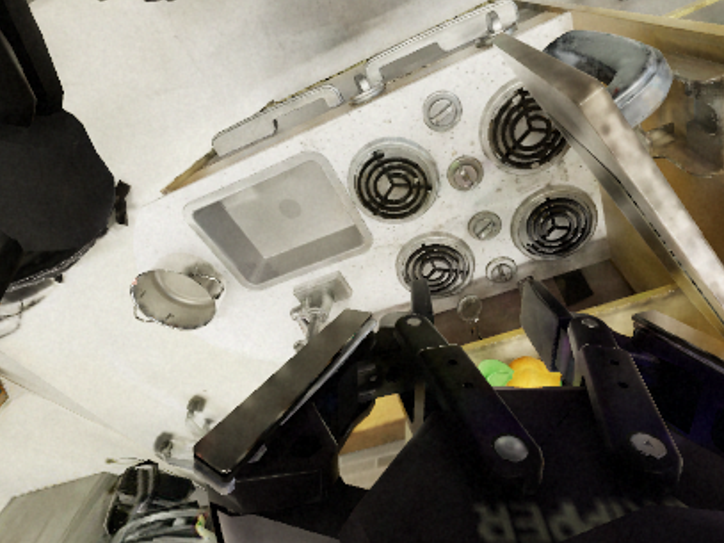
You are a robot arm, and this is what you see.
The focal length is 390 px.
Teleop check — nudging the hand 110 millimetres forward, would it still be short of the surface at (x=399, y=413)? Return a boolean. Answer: True
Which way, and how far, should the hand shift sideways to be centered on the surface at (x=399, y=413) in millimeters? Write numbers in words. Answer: Left thirty-eight millimetres.
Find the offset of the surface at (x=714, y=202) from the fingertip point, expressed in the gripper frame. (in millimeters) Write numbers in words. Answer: Right two hundred ten millimetres; up sixteen millimetres; forward one hundred thirty-two millimetres.
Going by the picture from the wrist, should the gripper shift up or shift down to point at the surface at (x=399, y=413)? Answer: Down.
